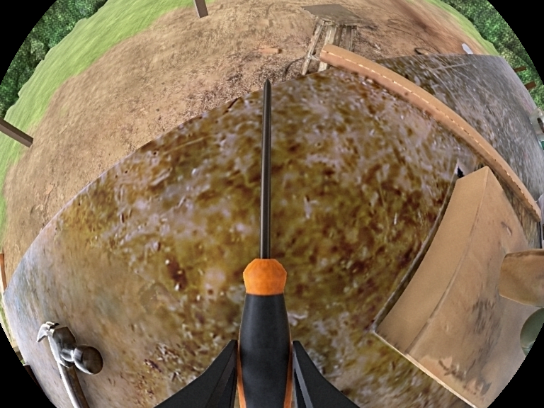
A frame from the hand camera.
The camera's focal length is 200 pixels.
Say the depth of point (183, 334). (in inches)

4.6

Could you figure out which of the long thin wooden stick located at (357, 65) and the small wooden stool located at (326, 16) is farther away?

small wooden stool

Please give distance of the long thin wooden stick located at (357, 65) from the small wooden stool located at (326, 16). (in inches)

35.9

